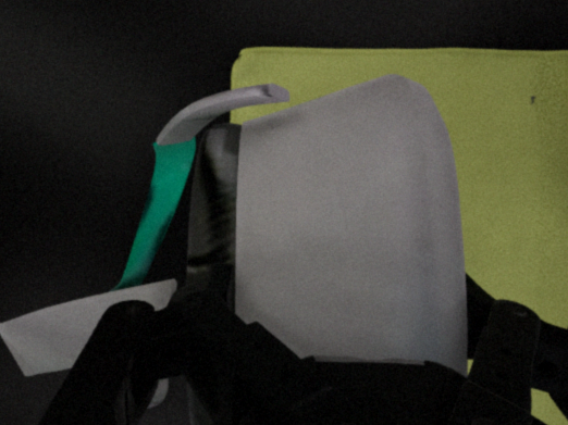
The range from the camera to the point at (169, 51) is 0.34 m.
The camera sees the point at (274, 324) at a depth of 0.13 m.
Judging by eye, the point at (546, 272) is 0.35 m from the camera.
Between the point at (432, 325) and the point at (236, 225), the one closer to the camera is the point at (432, 325).
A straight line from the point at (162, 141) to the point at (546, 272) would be 0.35 m long.
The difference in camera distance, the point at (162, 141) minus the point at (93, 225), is -0.13 m.
